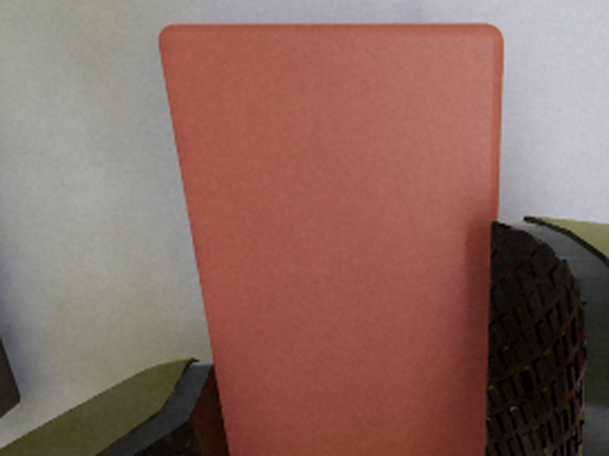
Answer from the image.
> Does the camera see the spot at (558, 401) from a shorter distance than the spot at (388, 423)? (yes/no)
yes
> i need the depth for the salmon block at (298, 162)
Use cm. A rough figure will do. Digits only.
6
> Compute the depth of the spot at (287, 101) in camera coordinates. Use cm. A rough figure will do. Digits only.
6
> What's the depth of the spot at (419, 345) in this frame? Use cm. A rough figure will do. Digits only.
6
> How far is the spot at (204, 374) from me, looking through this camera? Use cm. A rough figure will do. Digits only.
7
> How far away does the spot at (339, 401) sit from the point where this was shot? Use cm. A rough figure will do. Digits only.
7
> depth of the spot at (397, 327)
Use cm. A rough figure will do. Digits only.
6
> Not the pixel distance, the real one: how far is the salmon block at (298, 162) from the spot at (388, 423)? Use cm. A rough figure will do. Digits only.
3
